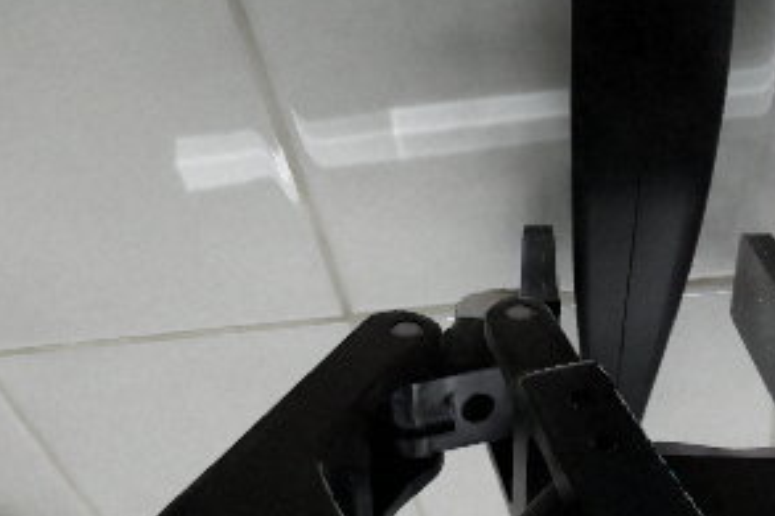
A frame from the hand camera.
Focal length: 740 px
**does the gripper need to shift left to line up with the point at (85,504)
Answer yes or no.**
Yes

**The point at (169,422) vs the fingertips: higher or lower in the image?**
Lower

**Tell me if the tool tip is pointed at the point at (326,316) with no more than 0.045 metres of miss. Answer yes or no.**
No

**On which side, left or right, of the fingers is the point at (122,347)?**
Left

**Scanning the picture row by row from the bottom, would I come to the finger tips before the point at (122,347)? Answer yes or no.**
No

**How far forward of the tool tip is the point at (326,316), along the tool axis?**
1.6 centimetres

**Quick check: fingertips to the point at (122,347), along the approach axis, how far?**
1.9 centimetres

